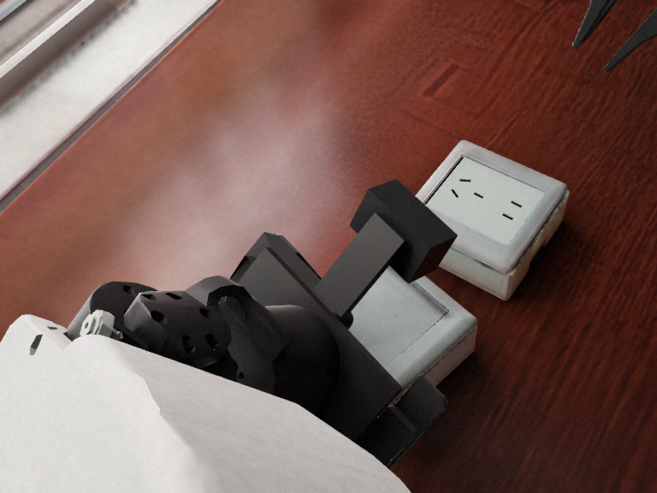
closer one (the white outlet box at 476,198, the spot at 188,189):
the white outlet box at 476,198
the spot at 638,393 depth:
49.1 centimeters
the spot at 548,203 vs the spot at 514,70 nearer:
the spot at 548,203
